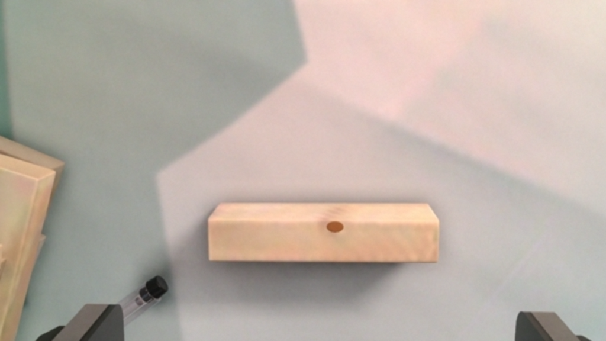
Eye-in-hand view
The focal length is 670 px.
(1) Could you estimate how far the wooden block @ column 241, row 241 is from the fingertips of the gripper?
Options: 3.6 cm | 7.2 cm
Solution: 7.2 cm
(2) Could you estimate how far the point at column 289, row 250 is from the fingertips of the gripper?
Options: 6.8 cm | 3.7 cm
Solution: 6.8 cm
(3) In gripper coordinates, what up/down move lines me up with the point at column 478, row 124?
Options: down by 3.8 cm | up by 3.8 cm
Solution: up by 3.8 cm
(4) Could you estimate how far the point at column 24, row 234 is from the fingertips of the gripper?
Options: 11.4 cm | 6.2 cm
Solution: 11.4 cm
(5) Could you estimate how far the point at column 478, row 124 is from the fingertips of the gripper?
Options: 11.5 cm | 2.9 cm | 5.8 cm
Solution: 11.5 cm
